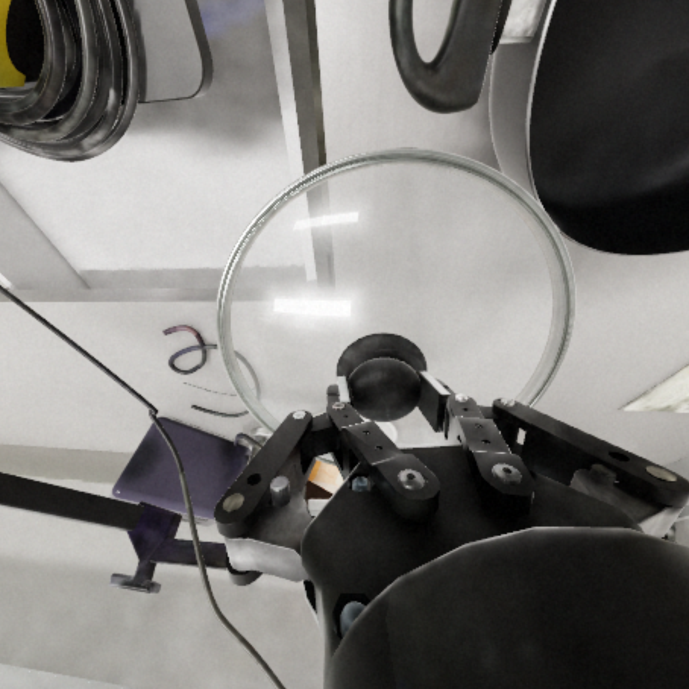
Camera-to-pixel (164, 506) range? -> 54.4cm.
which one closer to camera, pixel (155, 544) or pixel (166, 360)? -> Pixel (155, 544).
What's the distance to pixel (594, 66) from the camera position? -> 22.1cm.
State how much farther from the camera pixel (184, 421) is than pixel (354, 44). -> 44.3cm.
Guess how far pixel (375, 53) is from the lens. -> 22.0cm.
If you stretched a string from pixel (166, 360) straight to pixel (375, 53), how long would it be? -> 52.7cm.
